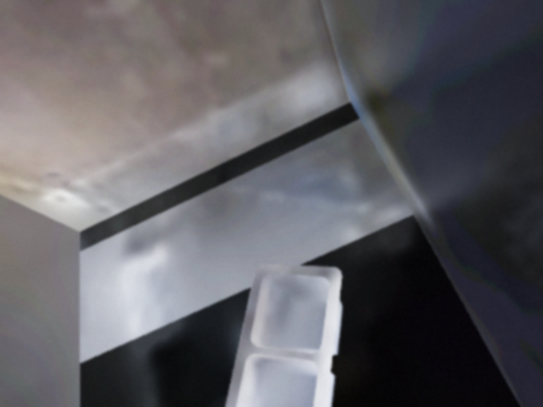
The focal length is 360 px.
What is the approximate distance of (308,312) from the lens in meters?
0.235

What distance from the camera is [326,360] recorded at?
0.166m

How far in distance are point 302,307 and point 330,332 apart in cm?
6.7

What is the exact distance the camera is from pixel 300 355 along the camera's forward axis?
0.172m

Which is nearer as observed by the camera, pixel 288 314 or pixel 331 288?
pixel 331 288

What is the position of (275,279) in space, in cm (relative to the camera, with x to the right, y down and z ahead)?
(0.2, 4.6, 20.6)

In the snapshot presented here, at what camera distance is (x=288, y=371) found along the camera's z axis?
0.705ft

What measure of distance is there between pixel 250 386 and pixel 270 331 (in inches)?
1.22

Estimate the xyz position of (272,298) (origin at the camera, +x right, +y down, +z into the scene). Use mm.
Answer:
(1, 58, 209)

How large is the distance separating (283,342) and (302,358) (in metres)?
0.045

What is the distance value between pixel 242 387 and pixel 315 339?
0.063 metres

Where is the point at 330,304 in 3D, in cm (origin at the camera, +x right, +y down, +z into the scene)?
(3.0, 5.4, 17.9)

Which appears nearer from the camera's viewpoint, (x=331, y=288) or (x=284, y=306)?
(x=331, y=288)

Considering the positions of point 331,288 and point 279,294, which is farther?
point 279,294

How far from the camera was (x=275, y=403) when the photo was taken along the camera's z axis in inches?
7.94

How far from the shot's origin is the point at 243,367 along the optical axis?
0.181 m

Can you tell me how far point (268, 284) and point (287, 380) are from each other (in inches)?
2.55

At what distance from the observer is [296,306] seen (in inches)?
9.14

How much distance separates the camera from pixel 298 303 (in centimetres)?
23.4

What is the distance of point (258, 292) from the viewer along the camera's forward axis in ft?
0.651
